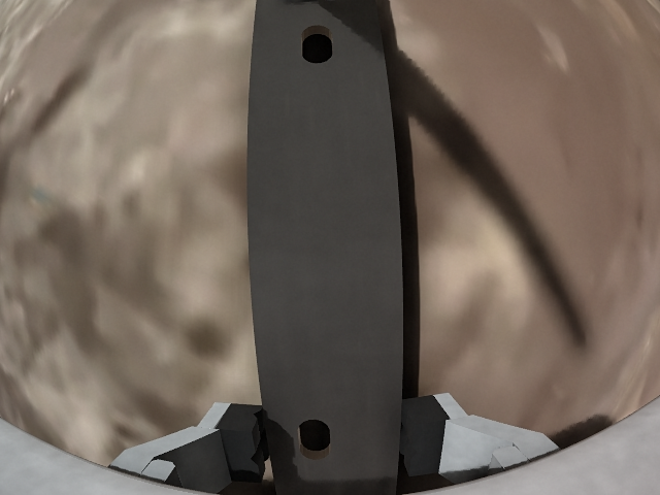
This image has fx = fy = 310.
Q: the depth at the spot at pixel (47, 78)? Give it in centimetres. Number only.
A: 8.7
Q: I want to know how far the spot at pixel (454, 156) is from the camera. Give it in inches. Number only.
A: 3.6
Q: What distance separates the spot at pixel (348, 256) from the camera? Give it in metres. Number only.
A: 0.076
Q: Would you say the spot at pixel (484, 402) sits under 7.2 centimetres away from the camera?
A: no
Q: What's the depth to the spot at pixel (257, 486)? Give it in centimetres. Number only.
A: 9.1
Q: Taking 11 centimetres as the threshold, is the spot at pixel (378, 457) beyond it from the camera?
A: no
